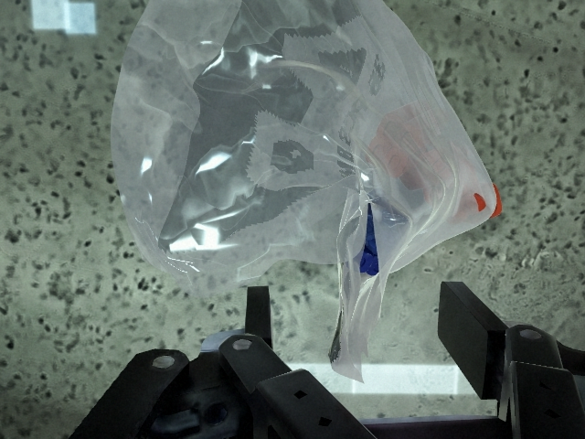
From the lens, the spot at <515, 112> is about 22 centimetres away.
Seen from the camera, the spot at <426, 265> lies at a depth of 22 centimetres.
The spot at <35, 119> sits 20 centimetres from the camera.
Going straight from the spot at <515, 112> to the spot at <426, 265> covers 8 centimetres.
